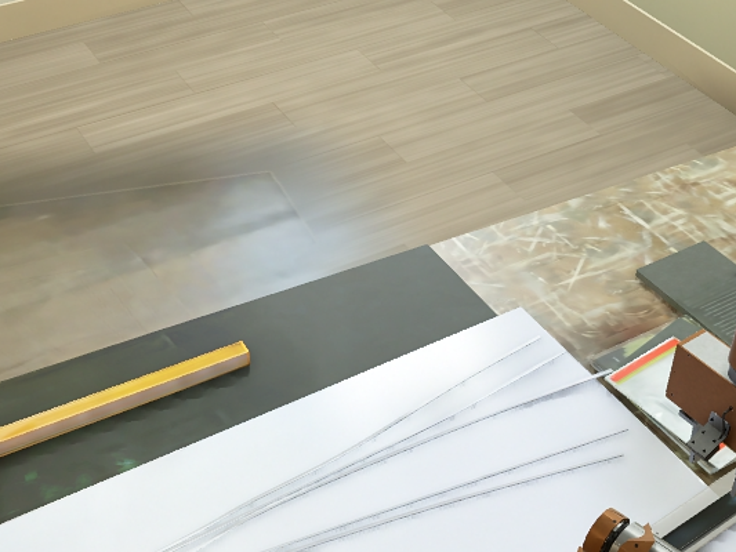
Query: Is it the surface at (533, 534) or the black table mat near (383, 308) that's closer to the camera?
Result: the surface at (533, 534)
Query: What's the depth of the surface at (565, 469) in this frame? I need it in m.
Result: 1.56 m
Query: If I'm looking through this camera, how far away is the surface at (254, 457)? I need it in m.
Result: 1.57 m
